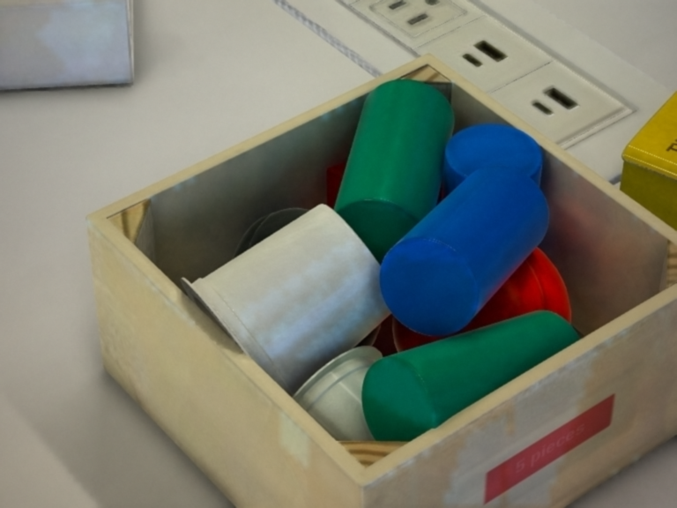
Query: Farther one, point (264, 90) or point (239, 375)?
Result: The more distant is point (264, 90).
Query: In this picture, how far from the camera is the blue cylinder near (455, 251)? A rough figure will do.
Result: Around 49 cm.
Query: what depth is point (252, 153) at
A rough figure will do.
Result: It's about 57 cm away.
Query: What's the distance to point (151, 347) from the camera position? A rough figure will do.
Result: 54 cm, roughly.
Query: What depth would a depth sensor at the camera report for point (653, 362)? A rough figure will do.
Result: Its depth is about 53 cm.
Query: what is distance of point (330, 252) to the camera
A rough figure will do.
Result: The depth is 51 cm.
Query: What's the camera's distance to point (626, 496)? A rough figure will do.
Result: Point (626, 496) sits about 54 cm away.
